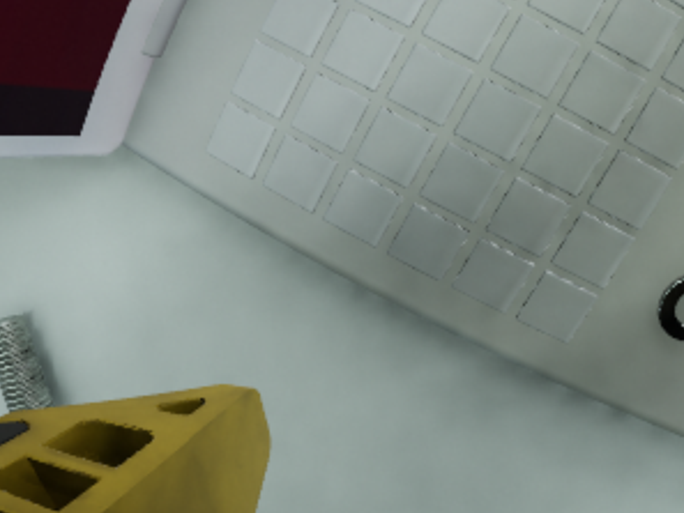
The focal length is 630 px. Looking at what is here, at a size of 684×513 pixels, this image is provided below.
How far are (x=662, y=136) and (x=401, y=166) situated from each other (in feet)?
0.211

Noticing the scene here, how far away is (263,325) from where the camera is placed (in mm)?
199

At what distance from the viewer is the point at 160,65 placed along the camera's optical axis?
0.163 m

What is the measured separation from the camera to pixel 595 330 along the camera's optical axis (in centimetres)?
15.4

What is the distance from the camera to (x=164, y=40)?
158 millimetres

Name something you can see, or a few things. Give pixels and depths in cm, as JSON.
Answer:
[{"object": "large steel bolt", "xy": [24, 389], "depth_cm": 21.8}]

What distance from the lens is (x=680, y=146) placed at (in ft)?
0.435

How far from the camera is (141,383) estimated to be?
221 mm

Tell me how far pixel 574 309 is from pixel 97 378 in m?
0.173

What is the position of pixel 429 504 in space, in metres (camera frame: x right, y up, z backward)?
(0.026, -0.086, -0.204)

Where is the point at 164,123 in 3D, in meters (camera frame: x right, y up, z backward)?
(-0.050, 0.035, -0.168)

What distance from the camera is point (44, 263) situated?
0.219m

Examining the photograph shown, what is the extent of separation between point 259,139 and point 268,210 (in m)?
0.019

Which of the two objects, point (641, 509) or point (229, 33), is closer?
point (229, 33)

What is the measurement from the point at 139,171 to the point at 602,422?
0.538 ft

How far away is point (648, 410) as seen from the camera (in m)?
0.158
